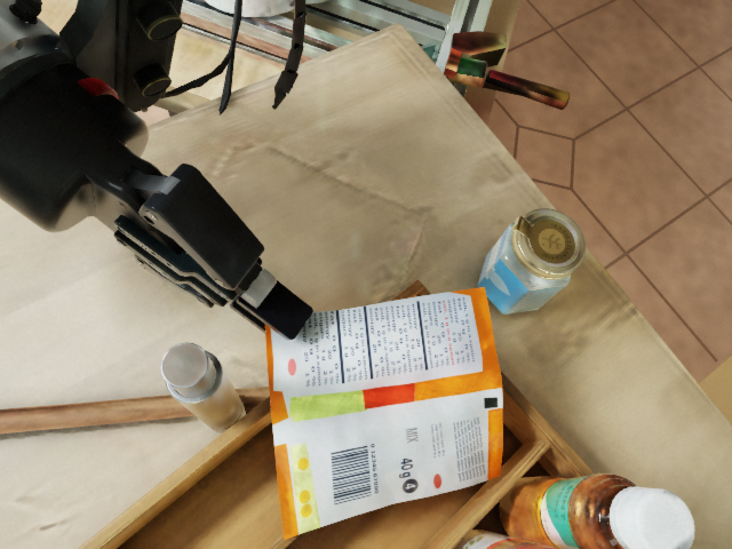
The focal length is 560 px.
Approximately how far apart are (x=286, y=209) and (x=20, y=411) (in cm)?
22.2

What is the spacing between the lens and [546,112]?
1693 mm

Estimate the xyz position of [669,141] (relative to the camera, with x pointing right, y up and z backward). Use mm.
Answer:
(951, 417, -1711)

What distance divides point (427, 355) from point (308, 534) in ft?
0.459

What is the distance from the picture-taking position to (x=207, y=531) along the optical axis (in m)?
0.344

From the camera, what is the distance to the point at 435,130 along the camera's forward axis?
48.6 cm

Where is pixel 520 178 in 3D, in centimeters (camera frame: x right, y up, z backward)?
(13.4, 8.3, -47.8)

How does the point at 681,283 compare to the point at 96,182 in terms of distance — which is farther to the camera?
the point at 681,283

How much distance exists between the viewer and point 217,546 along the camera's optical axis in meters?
0.341

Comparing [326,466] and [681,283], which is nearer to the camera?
[326,466]

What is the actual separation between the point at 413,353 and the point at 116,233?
0.173 meters

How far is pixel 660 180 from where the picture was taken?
1650 mm

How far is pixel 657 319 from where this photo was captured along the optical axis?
4.840 ft

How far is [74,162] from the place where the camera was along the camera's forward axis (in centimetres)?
25.4

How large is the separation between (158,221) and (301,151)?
0.768 feet

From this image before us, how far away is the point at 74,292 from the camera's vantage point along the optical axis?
15.64 inches

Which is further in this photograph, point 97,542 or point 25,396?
point 25,396

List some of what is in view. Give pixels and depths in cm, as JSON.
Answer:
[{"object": "food packet", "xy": [378, 415], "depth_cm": 31.0}, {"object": "slim metallic grinder", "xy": [206, 394], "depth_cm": 25.4}]
